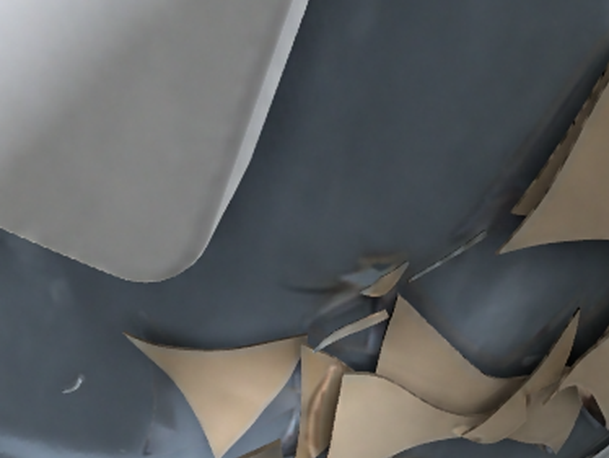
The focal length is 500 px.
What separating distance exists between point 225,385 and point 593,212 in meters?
0.127

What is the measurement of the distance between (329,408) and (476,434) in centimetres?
5.2

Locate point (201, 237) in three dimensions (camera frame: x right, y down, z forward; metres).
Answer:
(-0.015, 0.001, 0.073)

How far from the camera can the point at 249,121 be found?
7.0cm

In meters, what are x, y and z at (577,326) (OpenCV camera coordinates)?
(0.098, 0.035, 0.158)

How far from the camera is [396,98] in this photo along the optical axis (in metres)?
0.131

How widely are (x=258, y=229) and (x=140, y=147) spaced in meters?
0.077

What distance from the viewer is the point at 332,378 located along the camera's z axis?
16.0 cm

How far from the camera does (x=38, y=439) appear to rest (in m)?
0.176

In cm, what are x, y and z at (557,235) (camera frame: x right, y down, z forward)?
(7.3, 0.3, 13.1)

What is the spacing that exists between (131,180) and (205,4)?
2.8 cm

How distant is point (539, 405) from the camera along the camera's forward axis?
6.31 inches

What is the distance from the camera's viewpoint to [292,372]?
0.158m

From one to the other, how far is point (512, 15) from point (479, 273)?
77mm

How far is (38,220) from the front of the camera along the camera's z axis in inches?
2.81

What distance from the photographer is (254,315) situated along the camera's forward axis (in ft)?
0.503

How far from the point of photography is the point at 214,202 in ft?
0.236

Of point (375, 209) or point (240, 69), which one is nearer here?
point (240, 69)
